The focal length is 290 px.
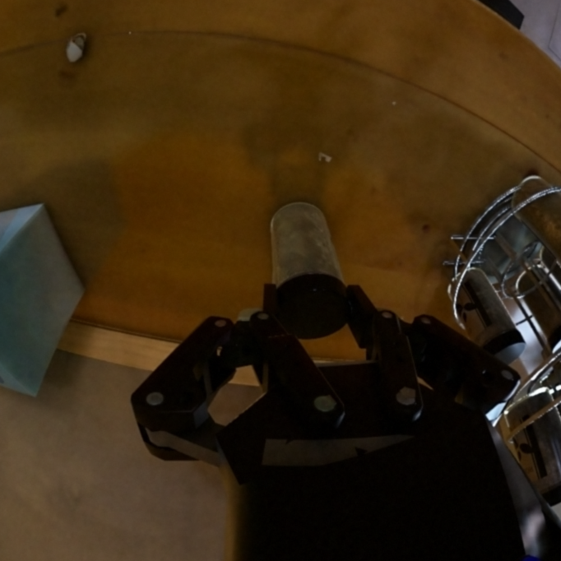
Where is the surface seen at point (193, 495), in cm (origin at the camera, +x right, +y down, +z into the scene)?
(-8.2, 20.4, 21.9)

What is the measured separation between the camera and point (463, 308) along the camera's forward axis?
8.90 inches

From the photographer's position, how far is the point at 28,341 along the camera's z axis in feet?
0.595

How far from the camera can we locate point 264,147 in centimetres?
18.4

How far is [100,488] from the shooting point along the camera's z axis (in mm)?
195

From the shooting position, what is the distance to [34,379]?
0.599 feet

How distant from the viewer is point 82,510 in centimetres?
17.3

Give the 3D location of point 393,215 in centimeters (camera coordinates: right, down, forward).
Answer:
(9.1, -5.2, 22.1)

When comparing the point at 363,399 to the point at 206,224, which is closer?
the point at 363,399

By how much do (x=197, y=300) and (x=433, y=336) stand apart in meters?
0.226

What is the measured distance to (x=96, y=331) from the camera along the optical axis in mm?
307

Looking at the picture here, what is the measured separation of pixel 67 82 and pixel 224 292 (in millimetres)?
229

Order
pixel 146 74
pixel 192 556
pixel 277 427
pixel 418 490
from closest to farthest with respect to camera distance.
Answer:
pixel 418 490, pixel 277 427, pixel 146 74, pixel 192 556

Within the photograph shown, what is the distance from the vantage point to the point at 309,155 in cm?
18.8

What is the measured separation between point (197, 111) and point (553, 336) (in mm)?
356

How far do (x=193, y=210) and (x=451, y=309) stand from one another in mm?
294

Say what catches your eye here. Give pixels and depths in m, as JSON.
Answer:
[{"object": "spice jar", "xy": [310, 244], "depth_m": 0.173}, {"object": "light blue box", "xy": [7, 255], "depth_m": 0.160}]

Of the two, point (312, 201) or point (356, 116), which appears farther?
point (312, 201)
